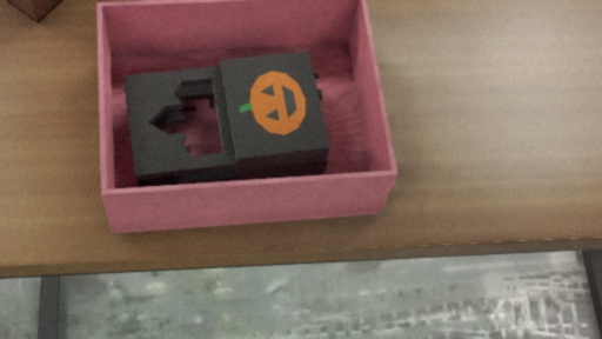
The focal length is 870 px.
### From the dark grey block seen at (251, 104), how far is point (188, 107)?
About 5.4 centimeters.

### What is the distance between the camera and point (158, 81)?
About 49.6 centimeters.

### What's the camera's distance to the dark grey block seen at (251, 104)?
About 48.9 centimeters.

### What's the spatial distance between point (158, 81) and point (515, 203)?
About 22.5 centimeters.

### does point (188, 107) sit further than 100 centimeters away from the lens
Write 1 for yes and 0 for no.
0

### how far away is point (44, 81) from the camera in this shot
About 53.0 centimeters.

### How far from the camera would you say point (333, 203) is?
About 49.0 centimeters.

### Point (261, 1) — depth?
About 50.6 centimeters.

